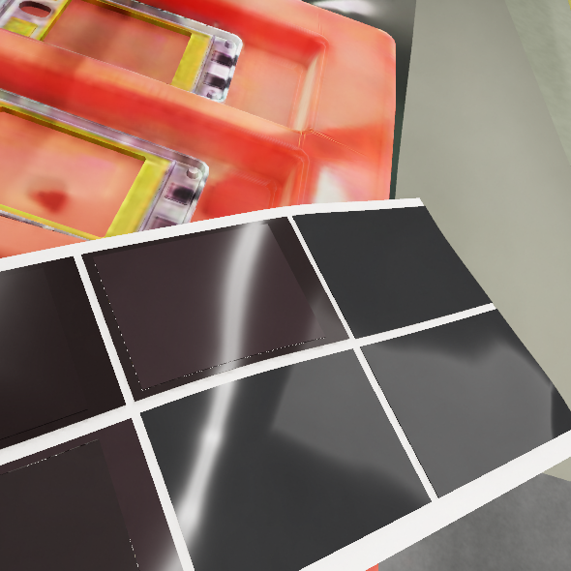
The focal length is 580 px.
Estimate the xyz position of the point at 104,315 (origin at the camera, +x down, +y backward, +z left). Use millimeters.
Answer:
(7, -132, 41)

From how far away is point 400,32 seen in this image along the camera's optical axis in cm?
39.1

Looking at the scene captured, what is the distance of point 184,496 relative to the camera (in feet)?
0.378

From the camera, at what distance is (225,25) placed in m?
0.248

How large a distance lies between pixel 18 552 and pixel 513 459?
11.6 cm

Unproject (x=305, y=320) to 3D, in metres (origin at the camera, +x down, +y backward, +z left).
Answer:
(0.009, -0.148, -0.005)

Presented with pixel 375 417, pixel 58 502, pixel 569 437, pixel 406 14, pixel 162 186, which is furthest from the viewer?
pixel 406 14

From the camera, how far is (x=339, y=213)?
178 mm

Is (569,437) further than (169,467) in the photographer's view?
Yes

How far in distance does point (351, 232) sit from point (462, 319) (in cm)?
4.2

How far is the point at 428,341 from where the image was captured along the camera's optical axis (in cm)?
16.3

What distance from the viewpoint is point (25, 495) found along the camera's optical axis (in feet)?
0.359

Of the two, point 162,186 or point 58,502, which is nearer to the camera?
point 58,502

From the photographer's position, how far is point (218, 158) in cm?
20.5

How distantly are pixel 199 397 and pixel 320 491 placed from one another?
3.3 centimetres

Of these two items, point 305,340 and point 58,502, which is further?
point 305,340

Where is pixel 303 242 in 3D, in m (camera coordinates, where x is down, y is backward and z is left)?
(-0.012, -0.165, -0.005)

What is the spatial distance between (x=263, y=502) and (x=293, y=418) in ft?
0.066

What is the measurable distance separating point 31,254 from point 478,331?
12.5 cm

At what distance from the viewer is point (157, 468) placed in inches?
4.62

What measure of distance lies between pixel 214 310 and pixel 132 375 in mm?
25

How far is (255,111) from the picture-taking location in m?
0.230

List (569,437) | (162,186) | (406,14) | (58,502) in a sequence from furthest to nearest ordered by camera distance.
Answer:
1. (406,14)
2. (162,186)
3. (569,437)
4. (58,502)
